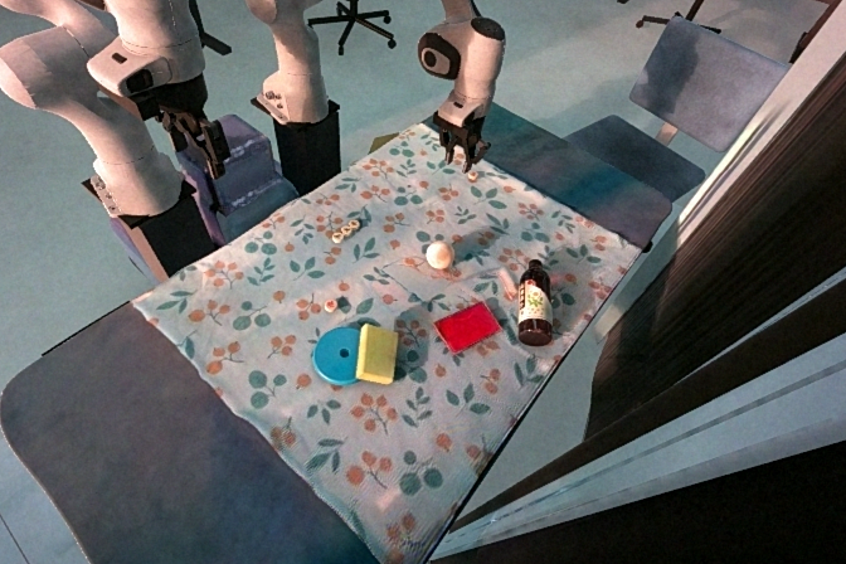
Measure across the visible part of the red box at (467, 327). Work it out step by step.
Real size ≈ 7.9 cm
Edges: (459, 311), (476, 344)
Size in pixels = √((476 - 459)² + (344 - 311)²) = 37 px
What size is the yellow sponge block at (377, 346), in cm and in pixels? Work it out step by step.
Real size ≈ 10.1 cm
Edges: (373, 382), (380, 327)
Size in pixels = √((380 - 373)² + (382 - 327)²) = 55 px
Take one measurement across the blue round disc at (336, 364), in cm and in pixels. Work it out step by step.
Real size ≈ 11.3 cm
Edges: (336, 327), (337, 385)
Size in pixels = √((337 - 336)² + (385 - 327)²) = 58 px
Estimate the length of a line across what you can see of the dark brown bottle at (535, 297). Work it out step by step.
Real size ≈ 17.8 cm
Edges: (534, 346), (537, 264)
Size in pixels = √((537 - 534)² + (346 - 264)²) = 82 px
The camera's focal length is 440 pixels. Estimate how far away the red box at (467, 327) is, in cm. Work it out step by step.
Distance = focal length · real size / size in pixels = 440 · 7.9 / 37 = 93.9 cm
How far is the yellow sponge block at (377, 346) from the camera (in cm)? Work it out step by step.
Distance = focal length · real size / size in pixels = 440 · 10.1 / 55 = 80.8 cm
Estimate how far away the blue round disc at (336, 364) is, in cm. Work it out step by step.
Distance = focal length · real size / size in pixels = 440 · 11.3 / 58 = 85.7 cm
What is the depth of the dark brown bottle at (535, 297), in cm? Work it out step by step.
Distance = focal length · real size / size in pixels = 440 · 17.8 / 82 = 95.5 cm
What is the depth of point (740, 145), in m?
0.995
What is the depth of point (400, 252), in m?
0.998
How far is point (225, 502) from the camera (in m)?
0.668
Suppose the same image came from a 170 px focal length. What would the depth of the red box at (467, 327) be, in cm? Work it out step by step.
Distance = focal length · real size / size in pixels = 170 · 7.9 / 37 = 36.3 cm
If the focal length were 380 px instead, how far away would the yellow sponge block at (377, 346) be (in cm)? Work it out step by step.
Distance = focal length · real size / size in pixels = 380 · 10.1 / 55 = 69.8 cm
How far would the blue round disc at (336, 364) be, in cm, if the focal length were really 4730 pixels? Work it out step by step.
Distance = focal length · real size / size in pixels = 4730 · 11.3 / 58 = 921.5 cm
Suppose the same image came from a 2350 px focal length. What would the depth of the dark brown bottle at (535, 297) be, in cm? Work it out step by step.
Distance = focal length · real size / size in pixels = 2350 · 17.8 / 82 = 510.1 cm
